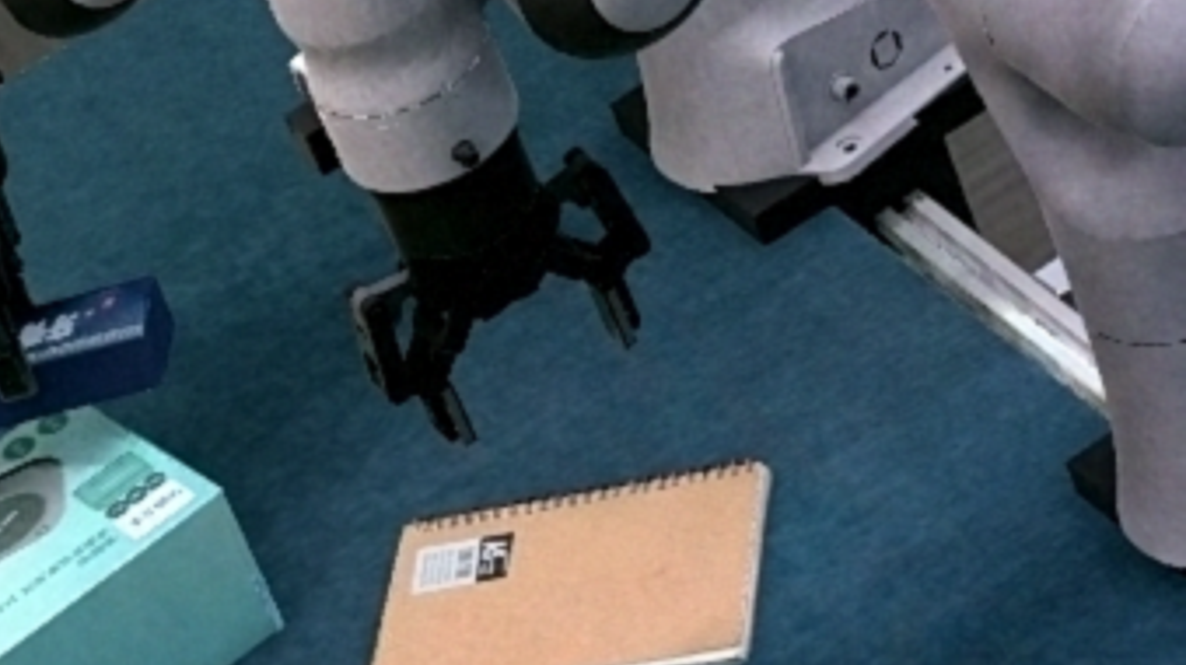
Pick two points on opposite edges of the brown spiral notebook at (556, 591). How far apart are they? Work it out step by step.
True size ≈ 21.6 cm
Edge pixels: (381, 621), (762, 558)
Apparent size = √((762 - 381)² + (621 - 558)²) = 386 px
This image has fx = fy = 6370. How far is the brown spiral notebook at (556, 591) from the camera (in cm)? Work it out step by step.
Depth = focal length · true size / apparent size = 6370 · 21.6 / 386 = 356.5 cm
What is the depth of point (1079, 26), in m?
3.013
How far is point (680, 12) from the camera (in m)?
2.861
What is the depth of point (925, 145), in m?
3.644
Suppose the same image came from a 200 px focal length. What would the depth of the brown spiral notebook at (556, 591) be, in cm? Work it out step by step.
Depth = focal length · true size / apparent size = 200 · 21.6 / 386 = 11.2 cm
